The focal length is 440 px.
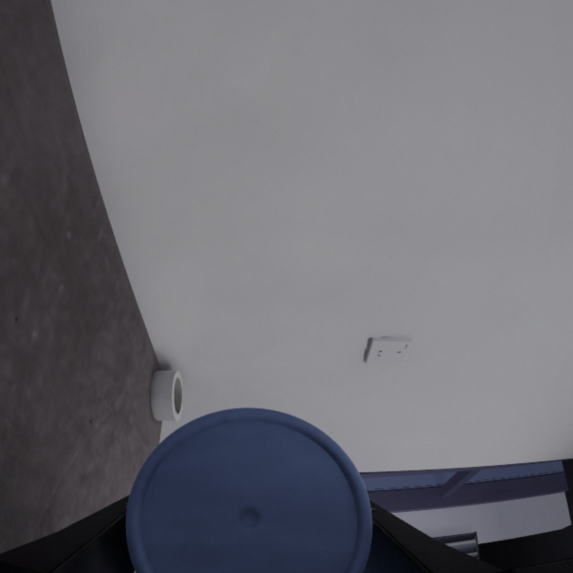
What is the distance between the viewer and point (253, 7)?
0.433 m

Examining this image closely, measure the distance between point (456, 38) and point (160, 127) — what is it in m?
0.386

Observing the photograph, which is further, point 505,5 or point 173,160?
point 173,160

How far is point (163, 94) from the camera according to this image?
0.506m

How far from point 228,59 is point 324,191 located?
0.233 m

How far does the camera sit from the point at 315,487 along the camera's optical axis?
0.293 feet

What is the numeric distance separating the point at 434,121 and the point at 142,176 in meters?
0.405

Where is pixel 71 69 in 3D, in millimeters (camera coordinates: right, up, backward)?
(-260, 287, -464)

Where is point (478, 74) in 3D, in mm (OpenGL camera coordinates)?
(241, 282, -483)

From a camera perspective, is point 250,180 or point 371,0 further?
point 250,180

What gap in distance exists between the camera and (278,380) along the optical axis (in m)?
0.987

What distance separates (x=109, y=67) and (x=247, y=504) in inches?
21.45

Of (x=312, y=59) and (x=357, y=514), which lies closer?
(x=357, y=514)

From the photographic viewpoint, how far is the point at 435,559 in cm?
7.4

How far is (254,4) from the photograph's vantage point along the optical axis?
1.411 feet

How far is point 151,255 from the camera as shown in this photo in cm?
70.2

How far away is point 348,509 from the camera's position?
86 mm
